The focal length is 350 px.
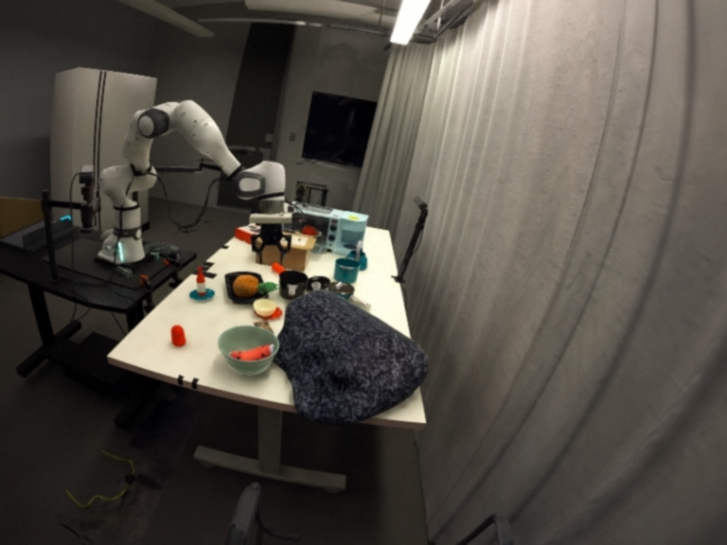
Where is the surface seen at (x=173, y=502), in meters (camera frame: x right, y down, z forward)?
(-0.787, 0.955, 1.085)

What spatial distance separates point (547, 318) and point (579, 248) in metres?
0.200

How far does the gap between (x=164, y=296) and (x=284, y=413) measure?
1534mm

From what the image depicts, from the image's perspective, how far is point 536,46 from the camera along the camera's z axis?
3.130ft

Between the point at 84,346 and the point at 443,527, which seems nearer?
the point at 443,527

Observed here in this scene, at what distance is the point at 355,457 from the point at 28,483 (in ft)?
5.276

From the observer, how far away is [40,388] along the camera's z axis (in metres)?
1.308

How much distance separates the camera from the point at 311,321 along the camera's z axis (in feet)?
3.101

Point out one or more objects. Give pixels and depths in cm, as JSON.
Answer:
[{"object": "black saucepan", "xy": [292, 278], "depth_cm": 139.2}, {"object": "office chair", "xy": [252, 505], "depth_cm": 59.3}, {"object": "teal pot", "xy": [351, 268], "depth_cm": 151.1}, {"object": "light green bowl", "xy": [246, 335], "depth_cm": 95.7}, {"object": "plush pineapple", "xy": [248, 284], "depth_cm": 124.5}]

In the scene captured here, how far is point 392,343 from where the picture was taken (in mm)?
917

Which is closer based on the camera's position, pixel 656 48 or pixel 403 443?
pixel 656 48

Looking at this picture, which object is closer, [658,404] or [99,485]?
[658,404]

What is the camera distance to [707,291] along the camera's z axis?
1.178 ft

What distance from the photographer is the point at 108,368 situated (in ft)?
4.623

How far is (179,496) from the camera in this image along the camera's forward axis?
3.687ft

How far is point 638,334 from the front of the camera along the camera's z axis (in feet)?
1.708

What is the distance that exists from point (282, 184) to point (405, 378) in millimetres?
716

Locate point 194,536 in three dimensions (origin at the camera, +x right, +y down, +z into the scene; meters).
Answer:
(-0.655, 1.026, 0.977)
